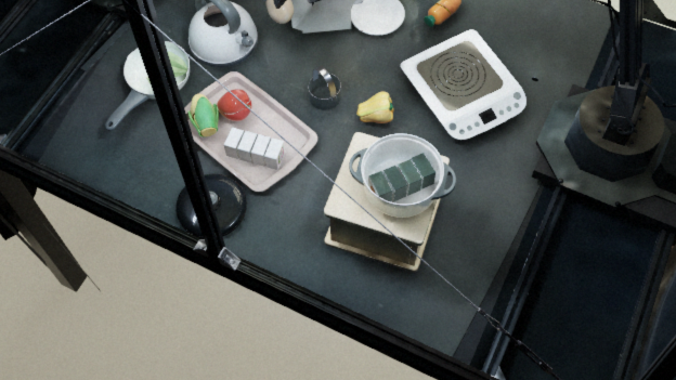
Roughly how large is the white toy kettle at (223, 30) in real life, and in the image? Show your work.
Actual size: about 12.4 cm
Edges: (189, 24), (257, 36)
Size in the image = sqrt((257 - 189)^2 + (36 - 24)^2) = 69 px
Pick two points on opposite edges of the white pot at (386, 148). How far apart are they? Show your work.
Actual size: about 12.0 cm
Edges: (367, 196), (437, 150)
Size in the image = sqrt((437 - 367)^2 + (196 - 150)^2) = 84 px
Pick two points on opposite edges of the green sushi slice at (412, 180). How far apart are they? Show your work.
Actual size: about 4.9 cm
Edges: (406, 161), (416, 192)
Size in the image = sqrt((416 - 406)^2 + (192 - 161)^2) = 33 px
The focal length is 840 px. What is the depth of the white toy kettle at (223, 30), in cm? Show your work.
Depth = focal length * actual size / size in the image = 840 * 12.4 / 69 = 151.0 cm
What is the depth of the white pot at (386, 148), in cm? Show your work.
Depth = focal length * actual size / size in the image = 840 * 12.0 / 84 = 120.0 cm
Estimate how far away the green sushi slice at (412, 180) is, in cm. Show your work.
Depth = focal length * actual size / size in the image = 840 * 4.9 / 33 = 124.7 cm
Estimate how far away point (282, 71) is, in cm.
149.7
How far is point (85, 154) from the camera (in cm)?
143.6
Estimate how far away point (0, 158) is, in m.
1.436
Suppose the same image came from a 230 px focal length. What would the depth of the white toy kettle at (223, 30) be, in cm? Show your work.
Depth = focal length * actual size / size in the image = 230 * 12.4 / 69 = 41.3 cm
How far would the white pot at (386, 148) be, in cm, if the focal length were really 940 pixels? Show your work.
Depth = focal length * actual size / size in the image = 940 * 12.0 / 84 = 134.3 cm
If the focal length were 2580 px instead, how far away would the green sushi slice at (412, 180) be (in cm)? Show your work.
Depth = focal length * actual size / size in the image = 2580 * 4.9 / 33 = 383.1 cm
